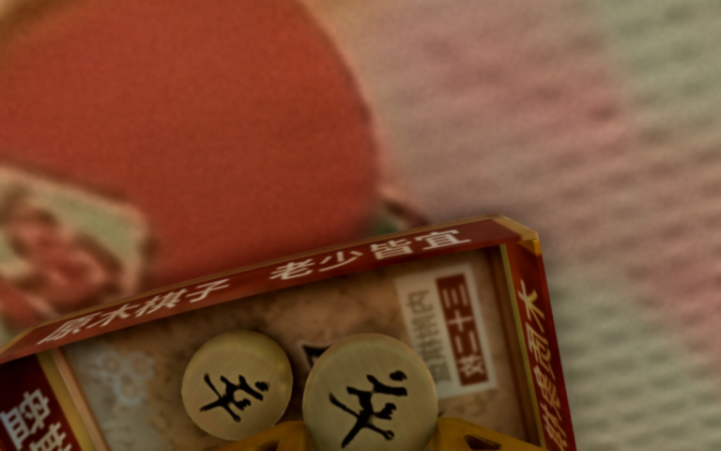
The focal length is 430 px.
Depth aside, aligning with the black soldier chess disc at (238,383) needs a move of 31 mm to the left and 0 mm up.
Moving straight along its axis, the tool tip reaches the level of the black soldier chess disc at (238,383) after 16 mm.
